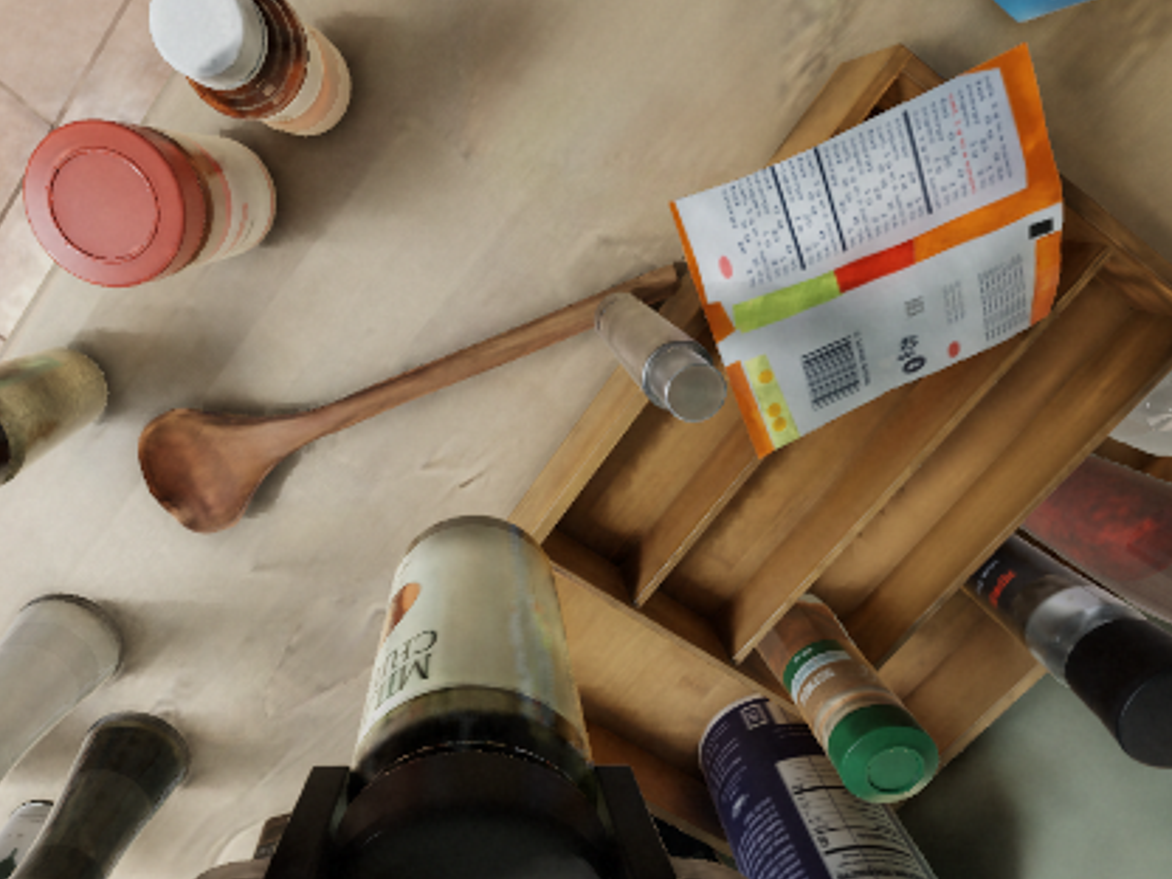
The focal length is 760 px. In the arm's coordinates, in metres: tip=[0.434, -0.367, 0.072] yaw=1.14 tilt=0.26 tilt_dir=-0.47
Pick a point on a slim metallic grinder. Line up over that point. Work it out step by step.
Slim metallic grinder: at (640, 345)
Going straight down, the gripper lands at: (476, 591)
Error right in the picture ≈ 0.058 m
Error up in the picture ≈ 0.060 m
Picture right, in the arm's axes = (cos(yaw), sin(yaw)) = (cos(1.14), sin(1.14)) = (0.418, 0.909)
Picture up, in the arm's axes = (-sin(yaw), cos(yaw)) = (-0.909, 0.418)
Move = error right · picture right + error up · picture up = 0.058 · (0.418, 0.909) + 0.060 · (-0.909, 0.418) = (-0.030, 0.078) m
New position = tip + move = (0.434, -0.367) + (-0.030, 0.078) = (0.404, -0.289) m
Length of the move = √((-0.030)² + 0.078²) = 0.084 m
Already lined up (within 0.02 m)? 0.084 ≥ 0.02, so no
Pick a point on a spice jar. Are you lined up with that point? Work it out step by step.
Spice jar: at (500, 640)
Going straight down, the gripper lands at: (476, 591)
Error right in the picture ≈ 0.006 m
Error up in the picture ≈ 0.026 m, after correcting for the viewing angle (in raw pixels, the point is below the landing spot)
Picture right, in the arm's axes = (cos(yaw), sin(yaw)) = (cos(1.14), sin(1.14)) = (0.418, 0.909)
Picture up, in the arm's axes = (-sin(yaw), cos(yaw)) = (-0.909, 0.418)
Move = error right · picture right + error up · picture up = 0.006 · (0.418, 0.909) + 0.026 · (-0.909, 0.418) = (-0.021, 0.016) m
New position = tip + move = (0.434, -0.367) + (-0.021, 0.016) = (0.413, -0.351) m
Length of the move = √((-0.021)² + 0.016²) = 0.026 m
Lined up (within 0.02 m)? 0.026 ≥ 0.02, so no
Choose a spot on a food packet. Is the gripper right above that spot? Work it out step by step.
Food packet: at (931, 195)
Going straight down, the gripper lands at: (476, 591)
Error right in the picture ≈ 0.171 m
Error up in the picture ≈ 0.111 m
Picture right, in the arm's axes = (cos(yaw), sin(yaw)) = (cos(1.14), sin(1.14)) = (0.418, 0.909)
Picture up, in the arm's axes = (-sin(yaw), cos(yaw)) = (-0.909, 0.418)
Move = error right · picture right + error up · picture up = 0.171 · (0.418, 0.909) + 0.111 · (-0.909, 0.418) = (-0.029, 0.202) m
New position = tip + move = (0.434, -0.367) + (-0.029, 0.202) = (0.405, -0.165) m
Length of the move = √((-0.029)² + 0.202²) = 0.204 m
Lined up (within 0.02 m)? 0.204 ≥ 0.02, so no
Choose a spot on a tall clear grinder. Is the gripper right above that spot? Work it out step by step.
Tall clear grinder: at (1153, 562)
Going straight down, the gripper lands at: (476, 591)
Error right in the picture ≈ 0.279 m
Error up in the picture ≈ -0.033 m, after correcting for the viewing angle (in raw pixels, the point is above the landing spot)
Picture right, in the arm's axes = (cos(yaw), sin(yaw)) = (cos(1.14), sin(1.14)) = (0.418, 0.909)
Picture up, in the arm's axes = (-sin(yaw), cos(yaw)) = (-0.909, 0.418)
Move = error right · picture right + error up · picture up = 0.279 · (0.418, 0.909) + (-0.033) · (-0.909, 0.418) = (0.147, 0.240) m
New position = tip + move = (0.434, -0.367) + (0.147, 0.240) = (0.581, -0.127) m
Length of the move = √(0.147² + 0.240²) = 0.281 m
Lined up (within 0.02 m)? 0.281 ≥ 0.02, so no
